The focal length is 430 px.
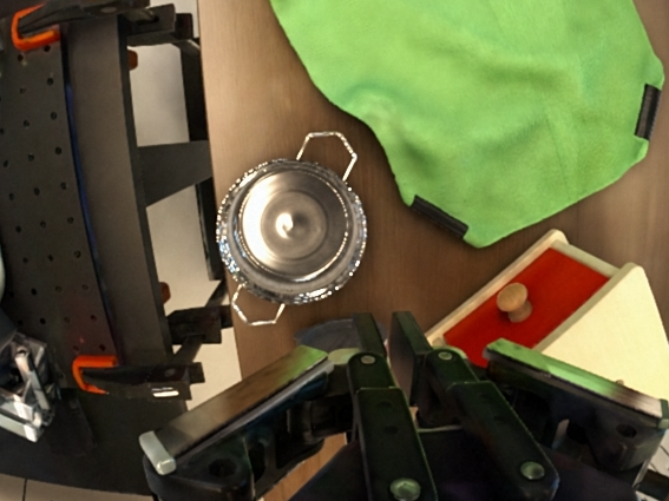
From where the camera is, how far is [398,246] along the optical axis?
0.320 meters

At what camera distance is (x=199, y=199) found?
958 mm

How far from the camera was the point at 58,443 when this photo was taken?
0.317m

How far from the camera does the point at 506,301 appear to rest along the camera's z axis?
0.271 metres

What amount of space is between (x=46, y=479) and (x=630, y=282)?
0.549 meters

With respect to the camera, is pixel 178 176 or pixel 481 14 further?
pixel 178 176

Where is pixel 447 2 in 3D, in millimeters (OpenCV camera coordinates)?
(86, -180, 272)

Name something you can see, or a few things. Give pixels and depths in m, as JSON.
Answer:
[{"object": "green cloth", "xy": [382, 6], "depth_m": 0.266}, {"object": "silver pot", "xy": [261, 226], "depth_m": 0.309}]

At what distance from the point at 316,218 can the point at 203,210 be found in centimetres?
72.1

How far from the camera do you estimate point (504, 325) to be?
0.930ft

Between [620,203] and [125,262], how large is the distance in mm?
409

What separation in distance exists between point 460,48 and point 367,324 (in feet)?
0.732

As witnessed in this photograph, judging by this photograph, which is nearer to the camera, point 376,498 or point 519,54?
point 376,498

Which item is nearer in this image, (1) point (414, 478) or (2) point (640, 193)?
(1) point (414, 478)

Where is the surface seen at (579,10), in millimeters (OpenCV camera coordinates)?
(203, -194, 273)

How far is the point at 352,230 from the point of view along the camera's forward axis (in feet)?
1.023

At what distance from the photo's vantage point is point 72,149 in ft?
0.823

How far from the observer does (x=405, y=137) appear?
279mm
